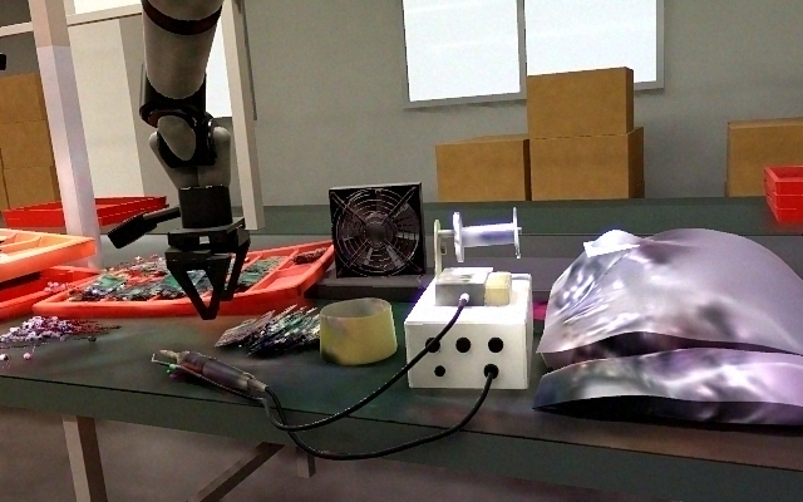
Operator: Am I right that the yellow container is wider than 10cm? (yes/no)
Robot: no
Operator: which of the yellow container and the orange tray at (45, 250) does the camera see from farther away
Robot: Looks like the orange tray.
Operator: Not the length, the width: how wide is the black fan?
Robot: Maybe 13.3cm.
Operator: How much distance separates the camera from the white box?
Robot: Roughly 60.0cm from the viewpoint.
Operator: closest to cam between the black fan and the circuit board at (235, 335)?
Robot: The circuit board is nearer.
